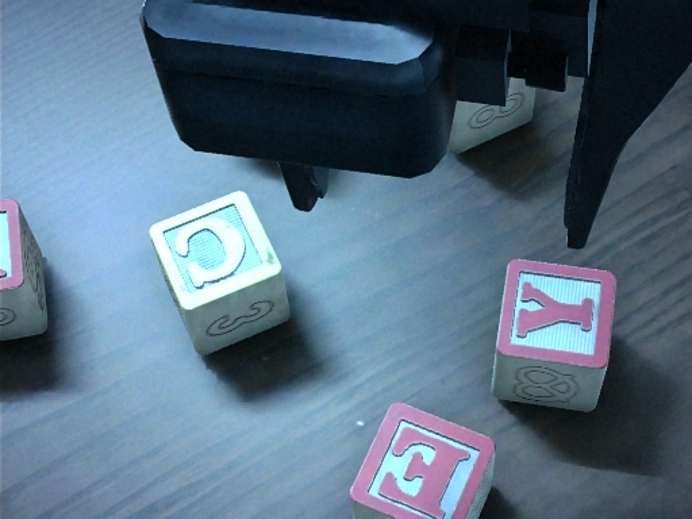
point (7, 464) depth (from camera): 40.7 cm
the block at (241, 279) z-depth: 39.8 cm
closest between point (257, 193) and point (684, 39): point (684, 39)
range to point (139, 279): 43.4 cm
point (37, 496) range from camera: 40.2 cm
